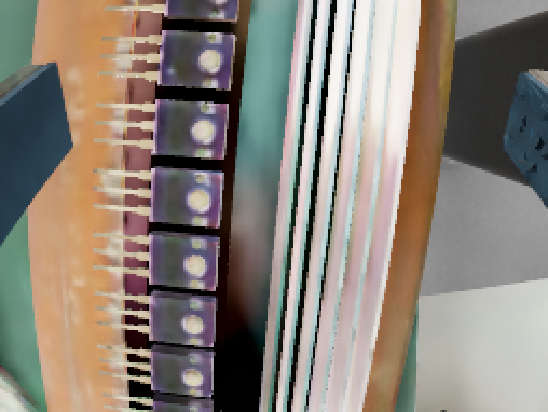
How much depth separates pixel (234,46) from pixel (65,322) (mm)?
22
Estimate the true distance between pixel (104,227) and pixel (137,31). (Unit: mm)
62
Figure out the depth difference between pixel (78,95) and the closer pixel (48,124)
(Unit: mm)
50
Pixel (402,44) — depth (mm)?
122
